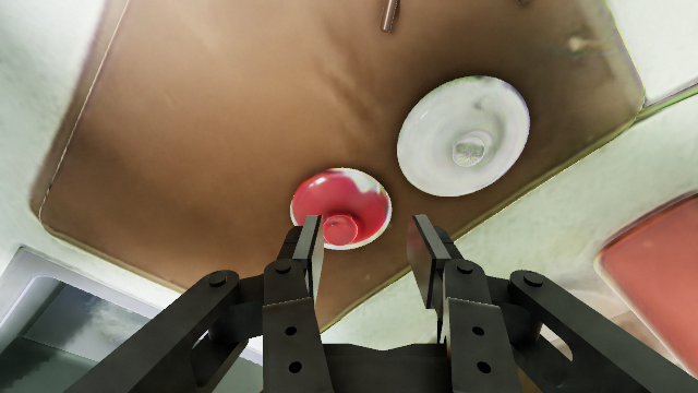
- what's the real distance point (136,340) to the chopstick at (384,24)
Report lengths in centimetres. Leave out the unit.
= 17.1
- Which is nearer to the camera, would you say: the chopstick at (384,24) or the red pot lid at (343,197)?
= chopstick
- Give an estimate of the distance between the white lid at (495,117) and the red pot lid at (343,197). Report lengths in centimetres. Leave out the unit.
= 11.3
- What's the depth to point (255,250)? Report lengths in centimetres. Leave out the unit.
= 26.7
- Please report the distance between the lens and point (259,119). Report lengths in centimetres. Leave out the unit.
= 19.7
- For this image, determine the depth of point (136,340). Report lengths in centimetres. Leave out the unit.
= 6.9
